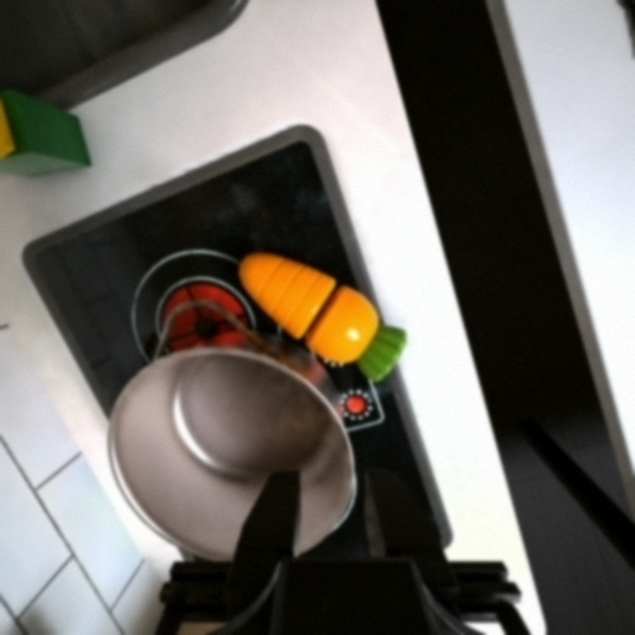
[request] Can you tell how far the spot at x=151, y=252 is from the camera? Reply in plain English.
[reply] I'd say 194 millimetres.
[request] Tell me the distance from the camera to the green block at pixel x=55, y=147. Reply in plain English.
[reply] About 166 millimetres from the camera.
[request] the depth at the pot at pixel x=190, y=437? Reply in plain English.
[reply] That's 220 millimetres.
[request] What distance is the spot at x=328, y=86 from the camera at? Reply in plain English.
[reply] It's about 168 millimetres away.
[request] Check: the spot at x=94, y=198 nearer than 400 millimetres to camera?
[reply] yes
